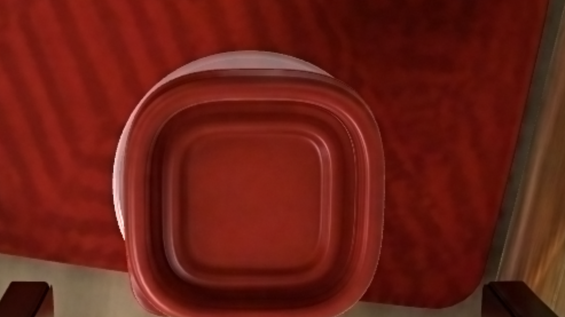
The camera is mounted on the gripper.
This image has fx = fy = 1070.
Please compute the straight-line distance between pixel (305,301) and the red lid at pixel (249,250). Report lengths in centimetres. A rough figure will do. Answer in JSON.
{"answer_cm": 2}
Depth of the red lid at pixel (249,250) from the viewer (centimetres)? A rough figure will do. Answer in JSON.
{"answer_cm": 28}
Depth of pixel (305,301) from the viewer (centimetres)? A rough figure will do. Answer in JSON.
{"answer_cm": 28}
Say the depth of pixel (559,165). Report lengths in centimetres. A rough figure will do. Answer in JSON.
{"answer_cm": 32}
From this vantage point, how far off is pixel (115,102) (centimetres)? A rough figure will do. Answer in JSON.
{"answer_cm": 34}
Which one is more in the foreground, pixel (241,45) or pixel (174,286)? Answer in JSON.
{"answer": "pixel (174,286)"}
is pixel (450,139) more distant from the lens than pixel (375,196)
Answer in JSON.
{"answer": true}
